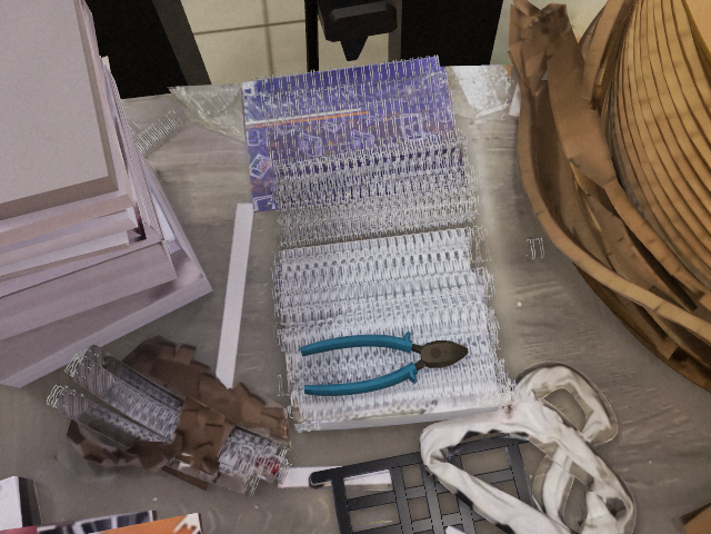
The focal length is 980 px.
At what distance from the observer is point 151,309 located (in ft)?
2.93

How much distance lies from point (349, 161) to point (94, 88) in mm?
435

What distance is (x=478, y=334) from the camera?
0.88m

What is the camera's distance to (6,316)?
2.474ft

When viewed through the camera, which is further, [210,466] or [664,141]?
[210,466]

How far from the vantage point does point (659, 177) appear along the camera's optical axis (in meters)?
0.77

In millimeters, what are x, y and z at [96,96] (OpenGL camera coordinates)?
(-146, 96, -551)

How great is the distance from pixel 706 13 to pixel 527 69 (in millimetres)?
399

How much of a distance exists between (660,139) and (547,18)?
24.1 centimetres

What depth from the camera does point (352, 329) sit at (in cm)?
88.5

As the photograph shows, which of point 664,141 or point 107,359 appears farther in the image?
point 107,359

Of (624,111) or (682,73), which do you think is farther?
(624,111)

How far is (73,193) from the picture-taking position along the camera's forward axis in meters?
0.53

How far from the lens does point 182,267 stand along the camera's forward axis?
0.84 meters

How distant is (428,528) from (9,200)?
1.640 ft

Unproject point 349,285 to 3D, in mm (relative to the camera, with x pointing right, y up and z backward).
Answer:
(-6, -17, -911)

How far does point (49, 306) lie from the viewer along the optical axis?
0.76 metres
